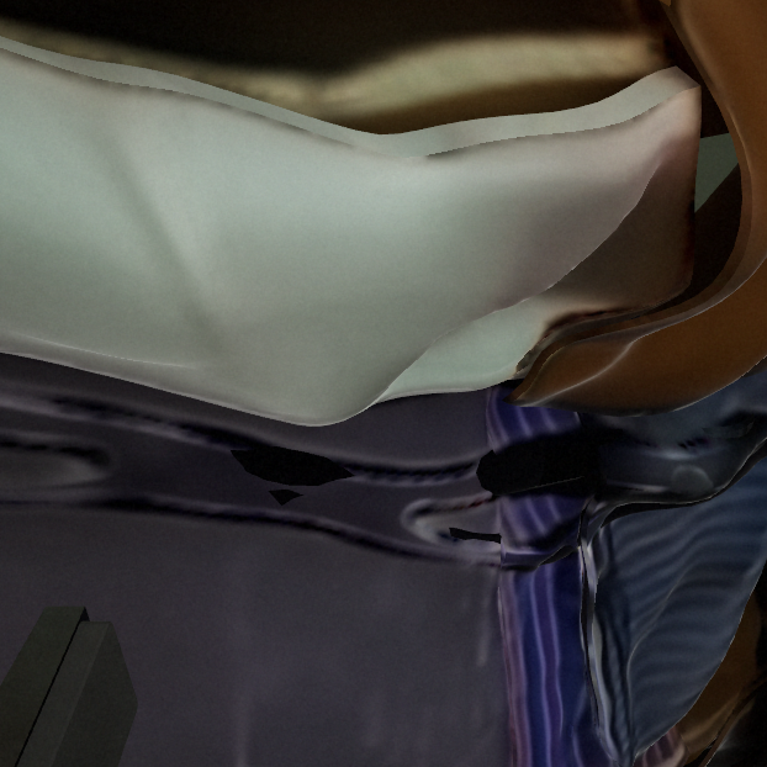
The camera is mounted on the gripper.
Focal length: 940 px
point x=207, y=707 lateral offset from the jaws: Left 67 mm
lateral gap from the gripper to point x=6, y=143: Left 56 mm
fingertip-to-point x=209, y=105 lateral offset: Left 35 mm
